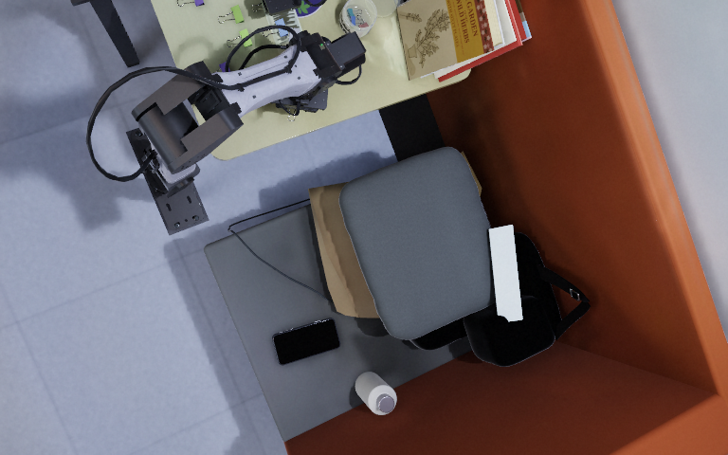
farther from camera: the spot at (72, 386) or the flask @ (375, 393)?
The spot at (72, 386), by depth.

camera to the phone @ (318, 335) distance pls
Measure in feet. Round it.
Maybe 5 ft.

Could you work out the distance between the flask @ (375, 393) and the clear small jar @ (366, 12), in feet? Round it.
Close to 3 ft.

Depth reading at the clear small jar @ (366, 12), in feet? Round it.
Somewhere near 4 ft.

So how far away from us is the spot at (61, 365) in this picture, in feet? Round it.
That's 6 ft.

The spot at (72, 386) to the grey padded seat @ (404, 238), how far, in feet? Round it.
The distance is about 4 ft.

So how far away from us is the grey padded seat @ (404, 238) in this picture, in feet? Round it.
Depth: 4 ft.

